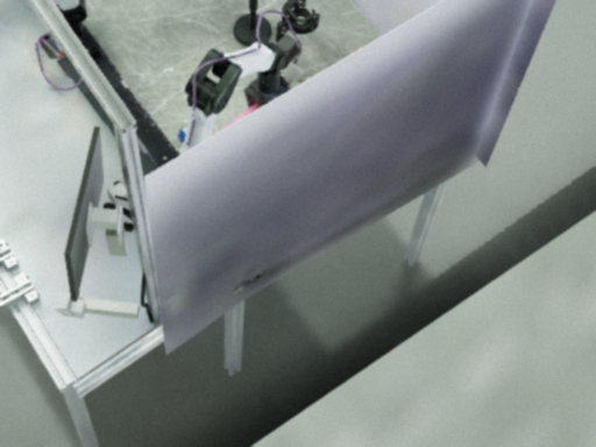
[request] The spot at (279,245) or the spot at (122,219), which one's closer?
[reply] Should be the spot at (122,219).
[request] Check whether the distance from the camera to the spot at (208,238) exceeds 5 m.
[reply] Nope.
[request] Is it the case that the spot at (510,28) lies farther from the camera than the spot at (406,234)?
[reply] Nope.
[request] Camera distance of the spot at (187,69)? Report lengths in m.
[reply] The spot at (187,69) sits about 3.21 m away.
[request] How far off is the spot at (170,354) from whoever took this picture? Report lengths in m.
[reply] About 3.61 m from the camera.
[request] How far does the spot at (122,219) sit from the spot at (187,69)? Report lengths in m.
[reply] 1.01 m or so.
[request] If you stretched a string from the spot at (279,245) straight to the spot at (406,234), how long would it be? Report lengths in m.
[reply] The distance is about 1.09 m.
